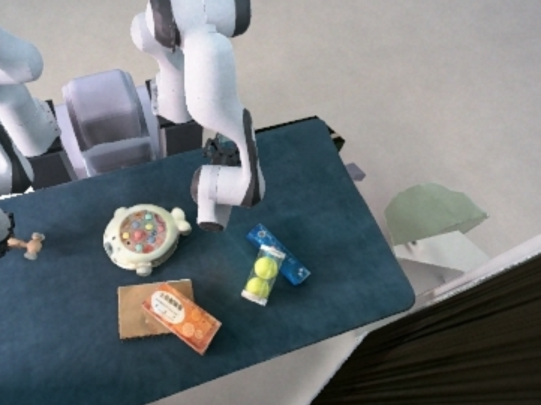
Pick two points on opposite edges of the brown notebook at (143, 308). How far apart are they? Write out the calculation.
True size ≈ 14.9 cm
Edges: (140, 285), (147, 338)
Size in pixels = √((147 − 140)² + (338 − 285)²) = 53 px
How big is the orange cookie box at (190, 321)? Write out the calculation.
True size ≈ 19.8 cm
Edges: (153, 292), (211, 338)
Size in pixels = √((211 − 153)² + (338 − 292)²) = 74 px
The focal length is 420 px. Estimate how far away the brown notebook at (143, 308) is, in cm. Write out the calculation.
Distance from the camera = focal length × true size / size in pixels = 420 × 14.9 / 53 = 118.1 cm
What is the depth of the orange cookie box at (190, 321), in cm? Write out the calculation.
Distance from the camera = focal length × true size / size in pixels = 420 × 19.8 / 74 = 112.4 cm
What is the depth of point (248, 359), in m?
1.148
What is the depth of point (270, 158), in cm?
143.1
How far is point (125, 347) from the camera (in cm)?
114.3
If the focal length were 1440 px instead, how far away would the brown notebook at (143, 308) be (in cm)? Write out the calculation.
Distance from the camera = focal length × true size / size in pixels = 1440 × 14.9 / 53 = 404.8 cm
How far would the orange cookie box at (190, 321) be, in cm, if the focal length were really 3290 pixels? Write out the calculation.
Distance from the camera = focal length × true size / size in pixels = 3290 × 19.8 / 74 = 880.3 cm
